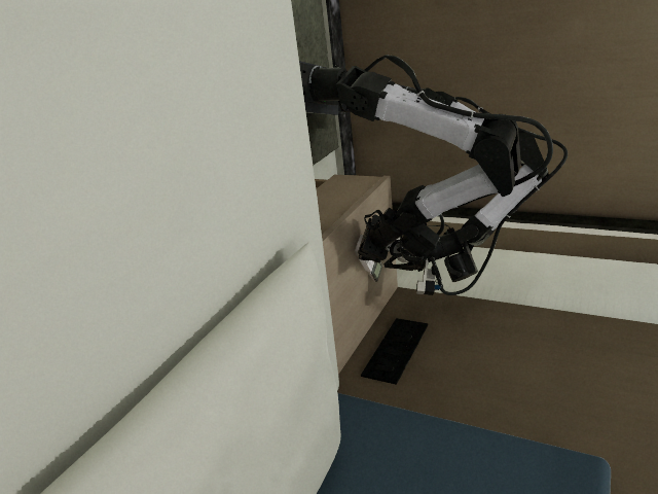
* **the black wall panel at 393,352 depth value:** 1.426 m
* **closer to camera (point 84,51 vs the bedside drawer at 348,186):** point 84,51
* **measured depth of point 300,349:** 0.788 m
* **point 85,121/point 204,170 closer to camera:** point 85,121
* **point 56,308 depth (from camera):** 0.533 m
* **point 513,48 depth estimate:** 1.694 m
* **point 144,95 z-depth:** 0.605 m
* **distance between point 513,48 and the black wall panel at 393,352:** 1.014 m
